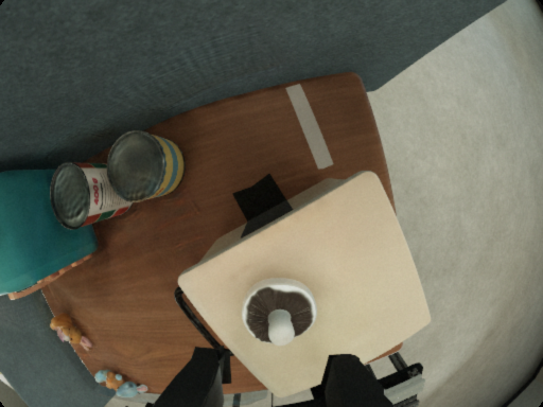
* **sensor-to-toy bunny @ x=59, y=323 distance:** 8.9 in
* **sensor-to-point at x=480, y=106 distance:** 33.1 in
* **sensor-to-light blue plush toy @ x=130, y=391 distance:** 10.1 in
